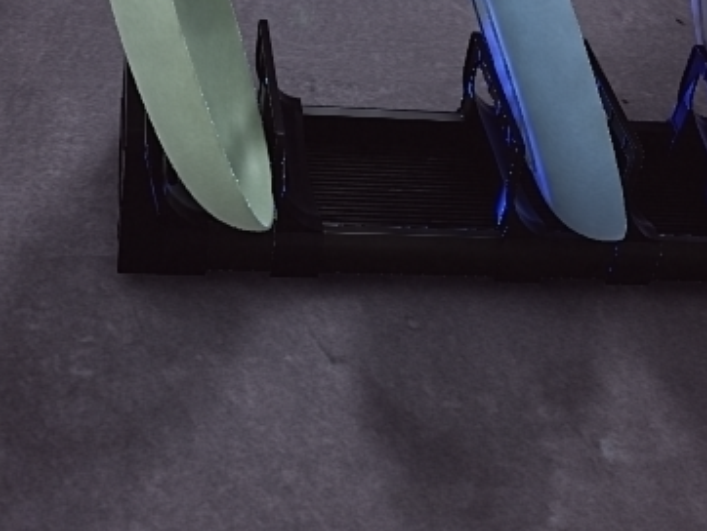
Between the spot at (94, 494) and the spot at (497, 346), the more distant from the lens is the spot at (497, 346).
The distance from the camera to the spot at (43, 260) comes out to 56.5cm.
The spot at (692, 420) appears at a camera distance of 55.1cm.
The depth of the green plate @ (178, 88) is 45.7cm.
